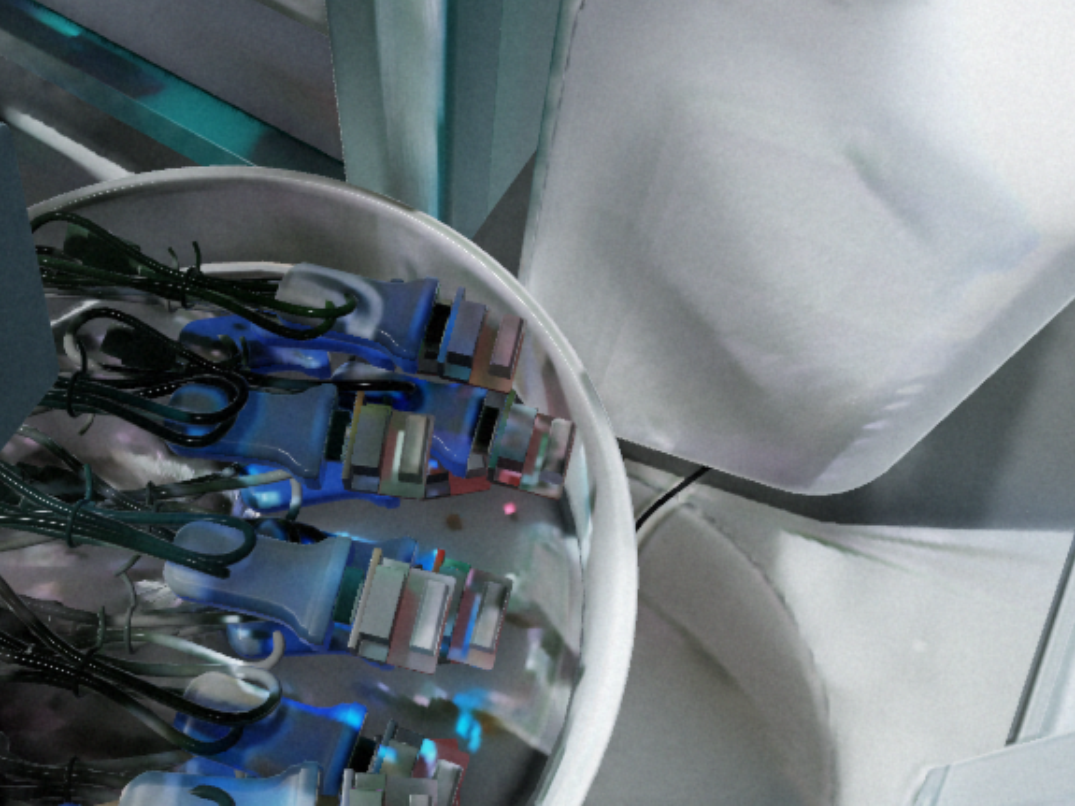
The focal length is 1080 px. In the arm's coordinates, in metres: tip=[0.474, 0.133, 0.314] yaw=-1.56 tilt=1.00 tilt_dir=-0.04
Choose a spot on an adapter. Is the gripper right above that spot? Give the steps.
Adapter: pixel (410, 309)
Going straight down, the gripper lands at: (460, 759)
Error right in the picture ~ -0.030 m
Error up in the picture ~ 0.136 m
Picture right, in the arm's axes = (cos(yaw), sin(yaw)) = (cos(-1.56), sin(-1.56)) = (0.011, -1.000)
Picture up, in the arm's axes = (-sin(yaw), cos(yaw)) = (1.000, 0.011)
Move = error right * picture right + error up * picture up = -0.030 * (0.011, -1.000) + 0.136 * (1.000, 0.011) = (0.136, 0.031) m
New position = tip + move = (0.474, 0.133) + (0.136, 0.031) = (0.610, 0.164) m
Distance to move = sqrt(0.136**2 + 0.031**2) = 0.139 m
Lined up (within 0.02 m)? 0.139 >= 0.02, so no
